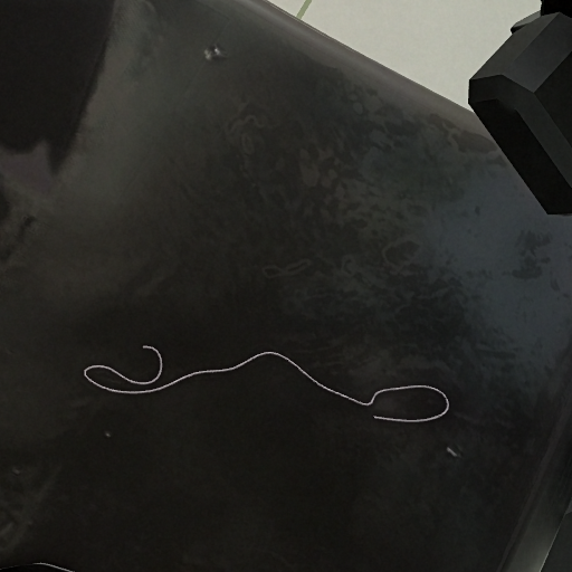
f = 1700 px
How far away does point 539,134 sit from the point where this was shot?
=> Its depth is about 22.1 inches.
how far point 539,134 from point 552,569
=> My estimate is 29.8 inches.
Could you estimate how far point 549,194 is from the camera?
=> Depth: 22.9 inches.
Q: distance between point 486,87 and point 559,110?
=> roughly 1.0 inches
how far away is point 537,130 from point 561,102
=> Looks like 0.5 inches.
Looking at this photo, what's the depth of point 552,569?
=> The depth is 49.8 inches.
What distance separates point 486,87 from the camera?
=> 22.3 inches or so.
